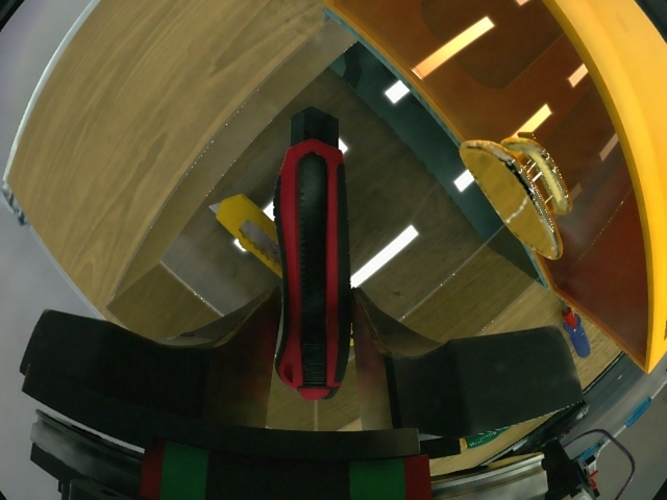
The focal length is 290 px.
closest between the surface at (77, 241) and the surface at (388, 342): The surface at (388, 342).
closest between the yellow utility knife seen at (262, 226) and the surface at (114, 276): The yellow utility knife seen at (262, 226).
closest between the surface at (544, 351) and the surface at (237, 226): The surface at (544, 351).
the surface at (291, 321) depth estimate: 5.4 in.
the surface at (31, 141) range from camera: 5.7 in.
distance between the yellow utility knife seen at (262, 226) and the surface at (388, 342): 4.4 in.
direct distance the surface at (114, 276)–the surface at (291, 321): 6.8 in.
